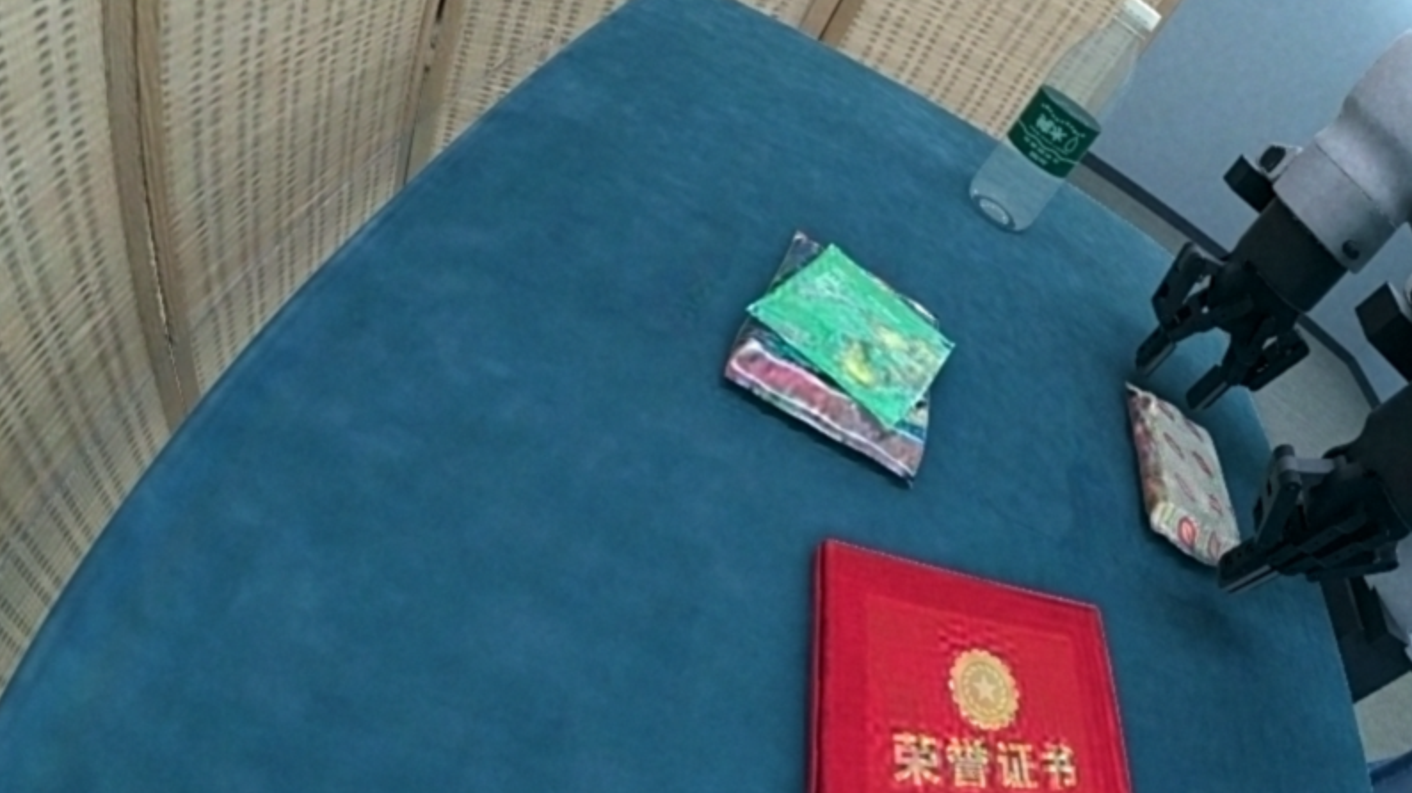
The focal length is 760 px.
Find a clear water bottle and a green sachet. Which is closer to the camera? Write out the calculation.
Clear water bottle: at (1059, 128), depth ~ 54.1 cm
Green sachet: at (909, 352), depth ~ 39.0 cm
Compare the depths: 39.0 < 54.1
Answer: green sachet
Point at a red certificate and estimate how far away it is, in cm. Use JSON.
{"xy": [957, 760], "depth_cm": 25.1}
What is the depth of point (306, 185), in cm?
76.3
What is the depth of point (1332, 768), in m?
0.350
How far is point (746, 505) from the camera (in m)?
0.305
